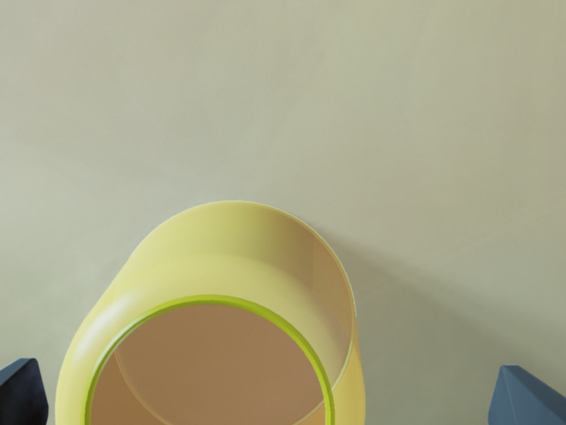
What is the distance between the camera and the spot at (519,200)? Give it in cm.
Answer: 18.8 centimeters
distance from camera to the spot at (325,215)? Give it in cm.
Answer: 18.6 centimeters
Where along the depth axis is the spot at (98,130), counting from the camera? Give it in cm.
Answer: 18.3 centimeters
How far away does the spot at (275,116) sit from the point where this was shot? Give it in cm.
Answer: 18.5 centimeters
